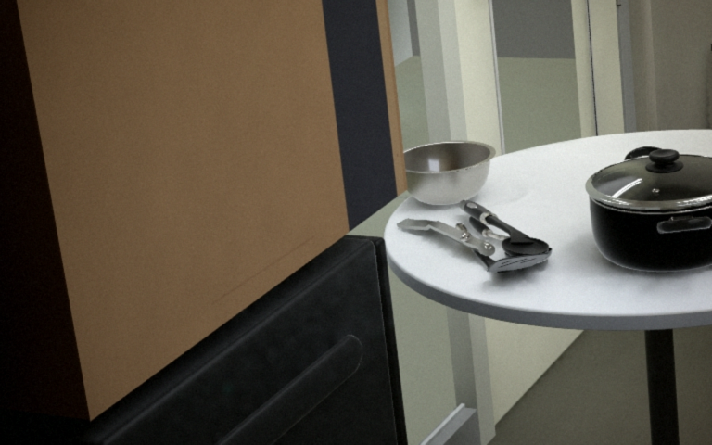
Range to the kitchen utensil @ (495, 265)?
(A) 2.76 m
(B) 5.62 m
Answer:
A
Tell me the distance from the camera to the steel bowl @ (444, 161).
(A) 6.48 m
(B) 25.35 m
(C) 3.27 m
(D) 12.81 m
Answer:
C
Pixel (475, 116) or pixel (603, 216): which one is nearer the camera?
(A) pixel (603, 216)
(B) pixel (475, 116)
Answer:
A
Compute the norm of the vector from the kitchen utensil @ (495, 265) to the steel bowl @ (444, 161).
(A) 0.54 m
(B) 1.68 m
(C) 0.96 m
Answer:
A
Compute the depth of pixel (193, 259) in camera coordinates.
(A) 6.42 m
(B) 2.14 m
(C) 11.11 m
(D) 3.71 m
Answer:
B
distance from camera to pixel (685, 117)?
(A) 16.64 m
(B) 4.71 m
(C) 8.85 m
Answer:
B
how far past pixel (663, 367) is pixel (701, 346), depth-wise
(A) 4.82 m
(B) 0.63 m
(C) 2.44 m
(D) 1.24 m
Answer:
D
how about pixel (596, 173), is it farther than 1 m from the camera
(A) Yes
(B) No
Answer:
A
